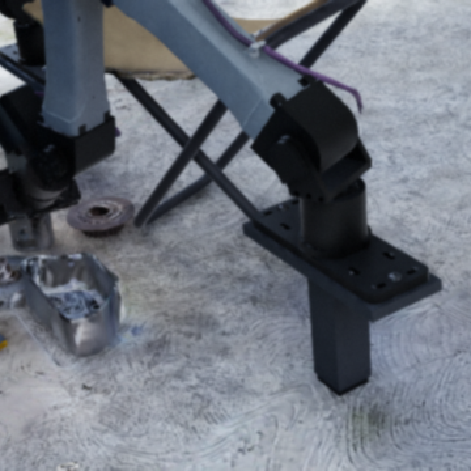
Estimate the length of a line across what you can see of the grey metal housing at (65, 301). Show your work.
Real size ≈ 9.7 cm
Endpoints: (43, 323), (104, 266)
Size in pixels = √((104 − 43)² + (323 − 266)²) = 83 px
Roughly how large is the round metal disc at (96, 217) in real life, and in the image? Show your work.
Real size ≈ 9.0 cm
Endpoints: (66, 217), (130, 217)
Size in pixels = 130 − 66 = 64 px
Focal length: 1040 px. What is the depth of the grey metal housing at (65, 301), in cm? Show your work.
Depth = focal length × real size ÷ size in pixels = 1040 × 9.7 ÷ 83 = 121.5 cm
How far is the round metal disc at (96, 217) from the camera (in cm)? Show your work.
Depth = focal length × real size ÷ size in pixels = 1040 × 9.0 ÷ 64 = 146.2 cm
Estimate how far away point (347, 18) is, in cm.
124.5
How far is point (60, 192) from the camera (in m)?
1.267
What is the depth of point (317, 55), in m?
1.294
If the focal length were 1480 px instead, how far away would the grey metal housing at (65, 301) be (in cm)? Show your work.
Depth = focal length × real size ÷ size in pixels = 1480 × 9.7 ÷ 83 = 173.0 cm
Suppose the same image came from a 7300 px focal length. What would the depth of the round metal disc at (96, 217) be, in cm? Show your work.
Depth = focal length × real size ÷ size in pixels = 7300 × 9.0 ÷ 64 = 1026.6 cm
